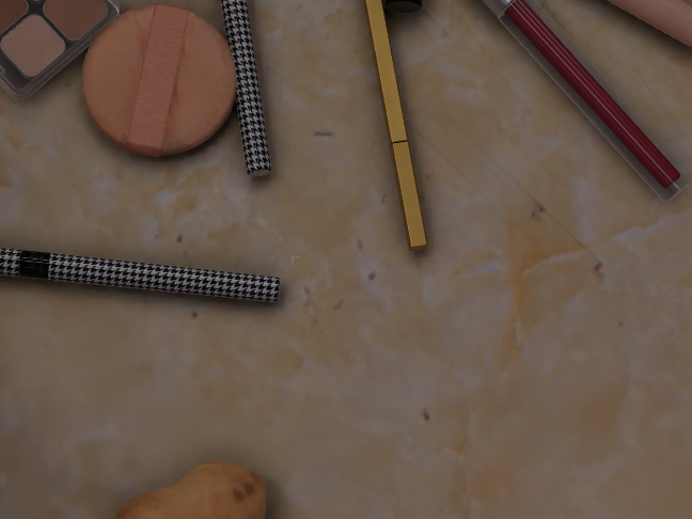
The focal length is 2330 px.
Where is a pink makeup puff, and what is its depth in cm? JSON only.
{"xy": [178, 68], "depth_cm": 86.6}
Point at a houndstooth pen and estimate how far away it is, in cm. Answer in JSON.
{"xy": [69, 270], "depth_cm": 84.6}
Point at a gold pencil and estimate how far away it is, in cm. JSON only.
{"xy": [371, 0], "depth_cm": 87.6}
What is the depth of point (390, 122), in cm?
86.3
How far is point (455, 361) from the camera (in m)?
0.848
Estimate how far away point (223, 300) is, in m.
0.853
